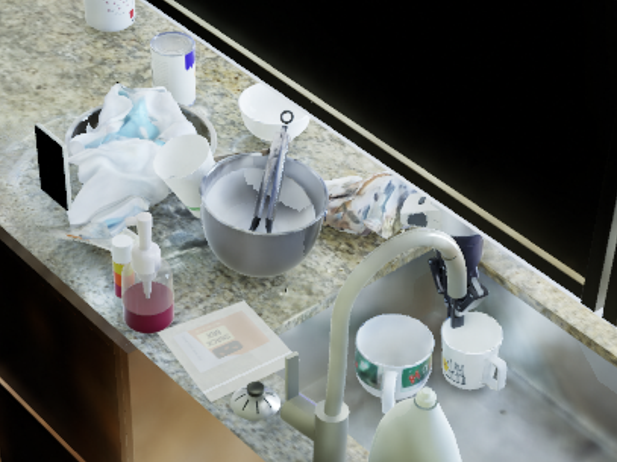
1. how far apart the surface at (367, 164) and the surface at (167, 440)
55 cm
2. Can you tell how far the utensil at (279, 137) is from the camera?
237 cm
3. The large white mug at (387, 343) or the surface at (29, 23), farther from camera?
the surface at (29, 23)
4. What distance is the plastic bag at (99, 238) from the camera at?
231 cm
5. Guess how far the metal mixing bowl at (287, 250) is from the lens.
228 cm
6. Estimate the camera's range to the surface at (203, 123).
255 cm
